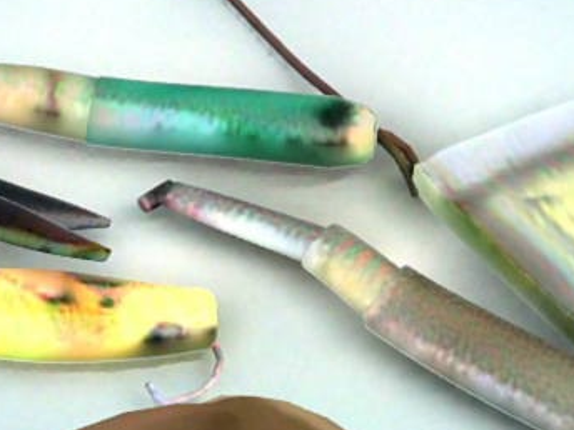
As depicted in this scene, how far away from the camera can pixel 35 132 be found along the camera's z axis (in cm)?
98.9

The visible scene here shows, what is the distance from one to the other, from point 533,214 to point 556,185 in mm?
12

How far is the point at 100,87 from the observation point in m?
0.985

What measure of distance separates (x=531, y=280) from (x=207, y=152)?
8.4cm

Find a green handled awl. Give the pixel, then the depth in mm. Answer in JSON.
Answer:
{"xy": [151, 115], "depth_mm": 981}

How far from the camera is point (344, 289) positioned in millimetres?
954

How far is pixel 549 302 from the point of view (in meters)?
0.951

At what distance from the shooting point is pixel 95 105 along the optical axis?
3.219 feet

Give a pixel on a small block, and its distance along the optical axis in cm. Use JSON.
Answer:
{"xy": [533, 207], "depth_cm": 97.3}

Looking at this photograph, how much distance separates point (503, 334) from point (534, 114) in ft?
0.243

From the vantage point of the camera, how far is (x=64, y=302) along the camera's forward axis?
0.939 meters

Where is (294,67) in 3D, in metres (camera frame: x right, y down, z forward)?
(0.002, -0.035, 1.015)

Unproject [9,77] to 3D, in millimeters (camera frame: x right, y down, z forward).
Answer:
(-65, -32, 986)

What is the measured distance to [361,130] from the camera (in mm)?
982

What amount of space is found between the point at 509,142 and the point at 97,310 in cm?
11.4

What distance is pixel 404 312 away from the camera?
947 mm
